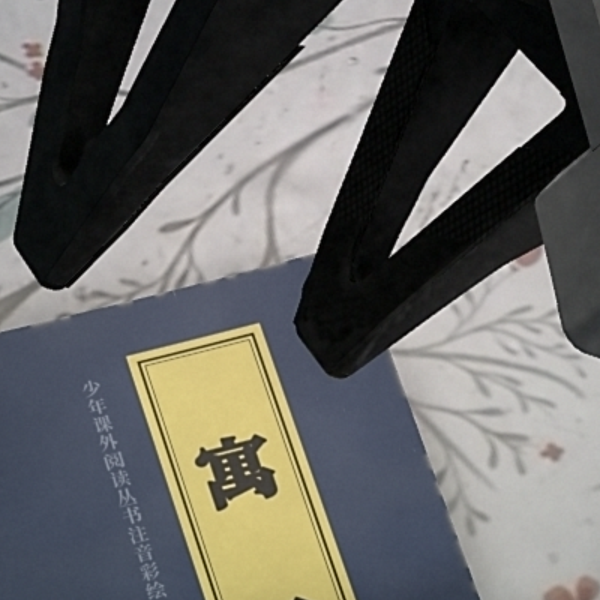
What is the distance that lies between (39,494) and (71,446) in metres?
0.011

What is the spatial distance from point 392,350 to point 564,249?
20.4 cm

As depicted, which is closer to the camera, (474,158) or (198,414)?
(198,414)

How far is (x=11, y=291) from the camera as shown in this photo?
669 millimetres

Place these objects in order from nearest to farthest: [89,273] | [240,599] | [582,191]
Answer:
[582,191] → [240,599] → [89,273]

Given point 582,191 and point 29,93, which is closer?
point 582,191

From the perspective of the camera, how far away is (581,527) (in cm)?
65.3

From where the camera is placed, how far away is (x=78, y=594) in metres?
0.627

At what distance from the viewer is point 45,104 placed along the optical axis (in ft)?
1.783

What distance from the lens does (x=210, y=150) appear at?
2.256 feet

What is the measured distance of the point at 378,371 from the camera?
652 mm

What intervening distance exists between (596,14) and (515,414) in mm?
202

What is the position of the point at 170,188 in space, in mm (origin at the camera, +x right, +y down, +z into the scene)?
(-25, -21, 683)

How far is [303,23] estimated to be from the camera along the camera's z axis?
1.647ft

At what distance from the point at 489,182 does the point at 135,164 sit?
6.2cm

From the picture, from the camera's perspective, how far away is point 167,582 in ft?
2.064

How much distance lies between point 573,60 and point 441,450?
19.6cm

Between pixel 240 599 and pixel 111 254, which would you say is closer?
pixel 240 599

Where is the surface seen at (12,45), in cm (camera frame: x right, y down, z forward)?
(-5.6, -4.9, 69.7)

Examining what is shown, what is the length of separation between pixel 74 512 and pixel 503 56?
0.392ft

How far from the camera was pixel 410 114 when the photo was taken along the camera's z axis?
573mm

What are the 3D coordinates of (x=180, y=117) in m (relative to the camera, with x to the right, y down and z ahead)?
(-0.017, -0.026, 0.513)

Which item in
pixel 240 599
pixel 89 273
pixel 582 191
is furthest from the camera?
pixel 89 273
